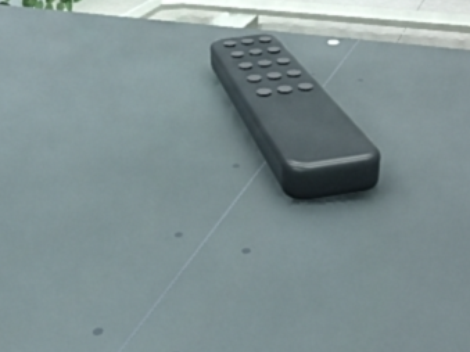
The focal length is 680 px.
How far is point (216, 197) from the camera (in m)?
0.245
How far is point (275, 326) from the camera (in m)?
0.186
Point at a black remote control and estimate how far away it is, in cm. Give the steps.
Location: (286, 115)
Edge pixels: (252, 138), (328, 94)
Size in the image = √((328 − 252)² + (138 − 94)²) = 88 px
Physical size ≈ 3.7 cm
Depth = focal length × physical size ÷ size in the image = 680 × 3.7 ÷ 88 = 28.6 cm
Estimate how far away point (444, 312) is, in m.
0.187
